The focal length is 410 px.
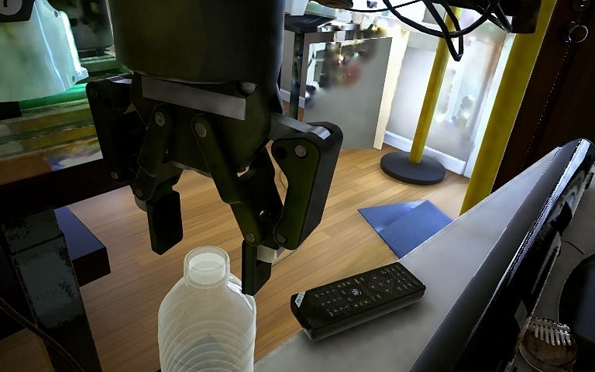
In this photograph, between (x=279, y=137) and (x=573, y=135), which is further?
(x=573, y=135)

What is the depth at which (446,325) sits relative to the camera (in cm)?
40.0

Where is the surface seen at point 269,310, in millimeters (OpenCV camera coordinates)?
(-90, 395, 1317)

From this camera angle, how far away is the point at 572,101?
54.69 inches

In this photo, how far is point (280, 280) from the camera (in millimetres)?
1439

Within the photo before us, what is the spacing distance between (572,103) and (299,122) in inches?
60.63

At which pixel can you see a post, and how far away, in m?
[477, 187], 1.212 m

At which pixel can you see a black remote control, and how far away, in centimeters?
(345, 294), 47.7 centimeters

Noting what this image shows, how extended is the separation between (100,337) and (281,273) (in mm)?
595

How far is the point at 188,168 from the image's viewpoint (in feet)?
0.703

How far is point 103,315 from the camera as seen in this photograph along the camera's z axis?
124.5cm

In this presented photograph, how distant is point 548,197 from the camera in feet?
1.974

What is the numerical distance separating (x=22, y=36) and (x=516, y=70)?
3.438 ft

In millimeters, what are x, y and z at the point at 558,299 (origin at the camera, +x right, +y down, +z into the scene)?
(339, 147, 537)

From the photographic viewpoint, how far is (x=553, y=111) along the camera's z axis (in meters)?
1.408

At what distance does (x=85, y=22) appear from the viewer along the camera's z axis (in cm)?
82.9

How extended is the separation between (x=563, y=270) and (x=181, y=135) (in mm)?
604

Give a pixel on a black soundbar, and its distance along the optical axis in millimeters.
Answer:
[510,284], 424 millimeters

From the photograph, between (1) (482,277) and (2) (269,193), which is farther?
(1) (482,277)
